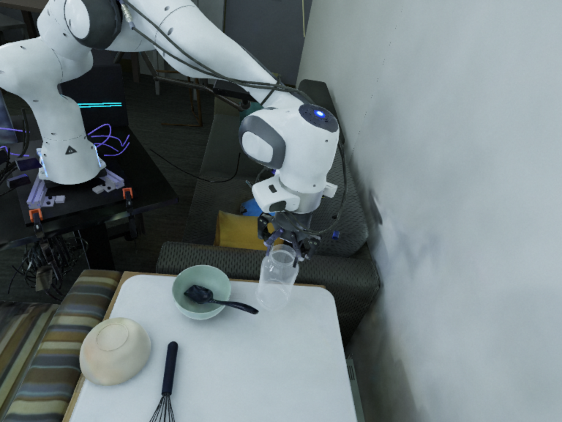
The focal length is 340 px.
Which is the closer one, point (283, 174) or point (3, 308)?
point (283, 174)

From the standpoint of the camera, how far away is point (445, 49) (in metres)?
0.951

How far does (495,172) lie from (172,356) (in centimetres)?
81.4

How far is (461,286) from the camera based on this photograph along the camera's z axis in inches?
30.90

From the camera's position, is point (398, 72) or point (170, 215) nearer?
point (398, 72)

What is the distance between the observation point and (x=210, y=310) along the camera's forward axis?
910mm

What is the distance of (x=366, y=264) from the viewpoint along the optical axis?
1.208 meters

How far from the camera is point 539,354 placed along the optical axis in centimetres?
57.5

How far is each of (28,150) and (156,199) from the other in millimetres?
499

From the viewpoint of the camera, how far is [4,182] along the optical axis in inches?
41.92

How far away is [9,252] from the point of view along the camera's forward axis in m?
1.739

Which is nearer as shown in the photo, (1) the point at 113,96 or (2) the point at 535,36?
(2) the point at 535,36

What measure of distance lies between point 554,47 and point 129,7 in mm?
767

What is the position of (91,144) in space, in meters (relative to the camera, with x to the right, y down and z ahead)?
(-0.582, -0.203, 1.047)

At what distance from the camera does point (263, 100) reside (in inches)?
27.23

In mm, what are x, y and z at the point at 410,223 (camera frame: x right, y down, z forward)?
(394, 37, 1042)

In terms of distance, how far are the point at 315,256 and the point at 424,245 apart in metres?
0.380
